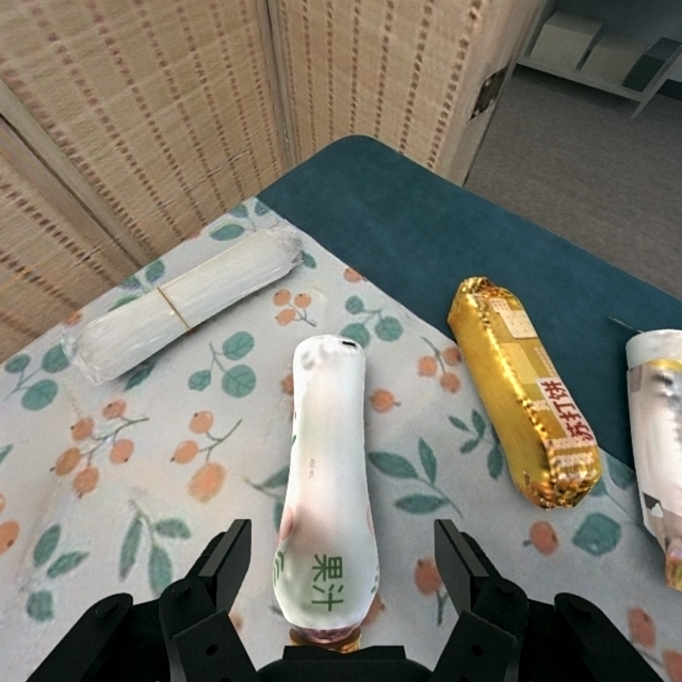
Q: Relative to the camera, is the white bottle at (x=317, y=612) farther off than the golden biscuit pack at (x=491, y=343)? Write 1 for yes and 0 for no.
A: 0
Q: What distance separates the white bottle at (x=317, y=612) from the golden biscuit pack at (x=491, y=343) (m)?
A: 0.227 m
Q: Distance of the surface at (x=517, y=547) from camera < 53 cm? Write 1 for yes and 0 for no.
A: 1
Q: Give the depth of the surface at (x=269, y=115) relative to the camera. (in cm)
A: 66.5 cm
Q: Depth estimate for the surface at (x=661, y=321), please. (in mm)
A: 325 mm
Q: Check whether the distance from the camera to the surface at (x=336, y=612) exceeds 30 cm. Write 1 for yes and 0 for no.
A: 0
